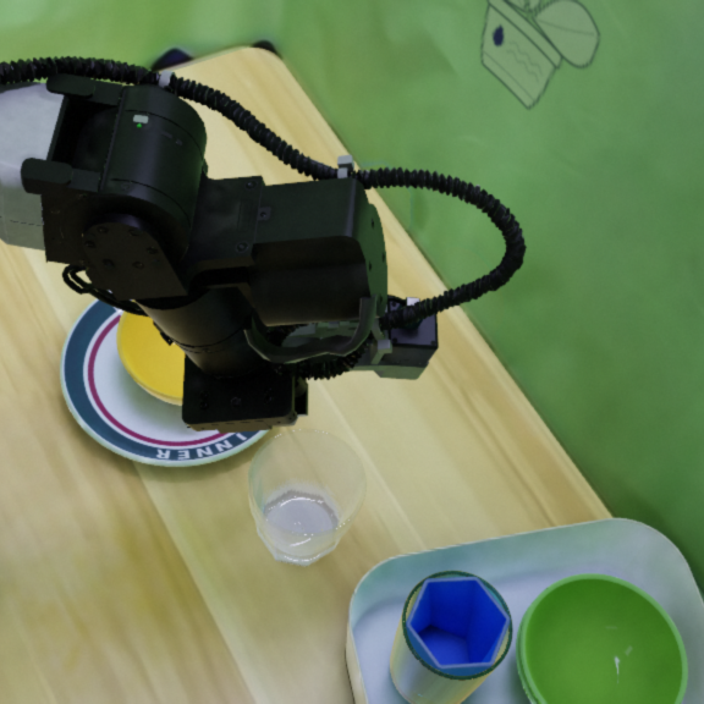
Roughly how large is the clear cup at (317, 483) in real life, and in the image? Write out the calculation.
True span ≈ 8.9 cm
Opposite edges: (255, 525), (358, 457)
Span in pixels = √((358 − 255)² + (525 − 457)²) = 123 px
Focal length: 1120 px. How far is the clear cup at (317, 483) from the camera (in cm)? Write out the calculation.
Distance = focal length × true span / span in pixels = 1120 × 8.9 / 123 = 81.0 cm
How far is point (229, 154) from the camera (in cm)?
107.8
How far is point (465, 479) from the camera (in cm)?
91.7
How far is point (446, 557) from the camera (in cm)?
81.1
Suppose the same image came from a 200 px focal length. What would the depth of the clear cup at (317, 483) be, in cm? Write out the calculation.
Distance = focal length × true span / span in pixels = 200 × 8.9 / 123 = 14.5 cm
